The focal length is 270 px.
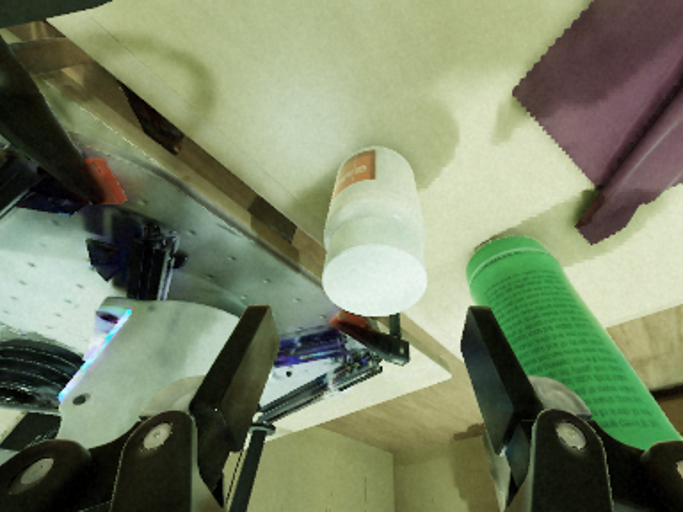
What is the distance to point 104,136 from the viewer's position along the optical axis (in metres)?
0.224

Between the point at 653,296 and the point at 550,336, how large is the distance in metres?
0.205

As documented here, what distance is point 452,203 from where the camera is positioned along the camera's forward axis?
0.184 metres

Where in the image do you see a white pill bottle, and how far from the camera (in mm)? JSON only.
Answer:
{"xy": [383, 191], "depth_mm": 122}

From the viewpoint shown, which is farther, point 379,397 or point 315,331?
point 379,397

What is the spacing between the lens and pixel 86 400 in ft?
0.766

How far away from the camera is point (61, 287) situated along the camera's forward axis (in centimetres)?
33.3

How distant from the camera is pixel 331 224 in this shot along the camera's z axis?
0.127 meters

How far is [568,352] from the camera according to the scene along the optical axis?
122 mm

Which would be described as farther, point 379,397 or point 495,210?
point 379,397

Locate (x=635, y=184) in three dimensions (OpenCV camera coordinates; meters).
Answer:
(0.188, -0.046, 0.150)

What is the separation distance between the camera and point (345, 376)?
1.248 feet

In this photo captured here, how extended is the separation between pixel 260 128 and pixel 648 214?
27.1 centimetres

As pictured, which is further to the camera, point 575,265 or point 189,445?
point 575,265

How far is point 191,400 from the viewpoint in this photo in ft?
0.227

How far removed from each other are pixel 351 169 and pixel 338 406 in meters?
0.527

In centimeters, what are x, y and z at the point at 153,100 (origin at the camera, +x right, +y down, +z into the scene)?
(-10.0, -8.6, 16.7)

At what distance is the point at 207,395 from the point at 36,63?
0.820ft
